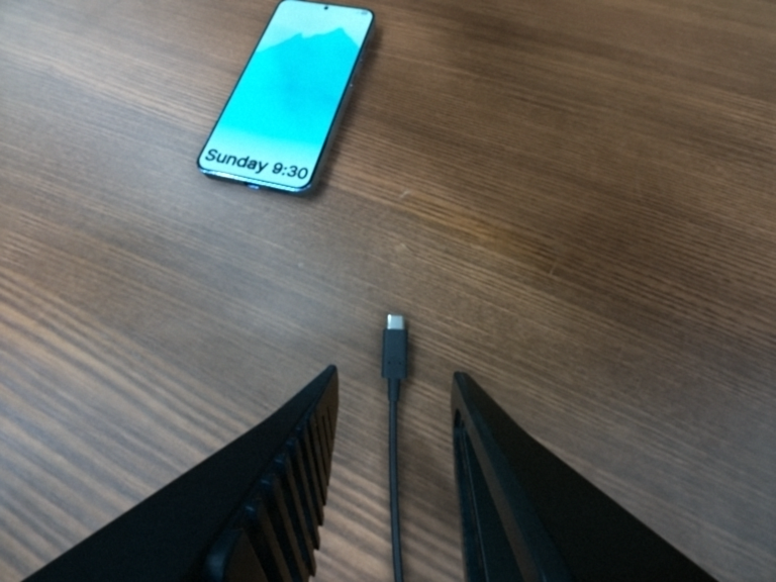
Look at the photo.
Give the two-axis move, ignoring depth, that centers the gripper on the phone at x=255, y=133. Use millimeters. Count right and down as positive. (-85, -76)
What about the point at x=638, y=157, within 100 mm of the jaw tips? No.
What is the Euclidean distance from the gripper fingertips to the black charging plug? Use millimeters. 35
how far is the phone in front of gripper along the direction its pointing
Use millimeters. 117
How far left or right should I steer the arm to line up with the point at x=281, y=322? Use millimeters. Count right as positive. -58
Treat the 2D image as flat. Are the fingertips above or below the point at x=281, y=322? Below.
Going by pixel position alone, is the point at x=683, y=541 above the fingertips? No.
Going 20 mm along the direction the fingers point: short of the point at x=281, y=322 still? Yes.
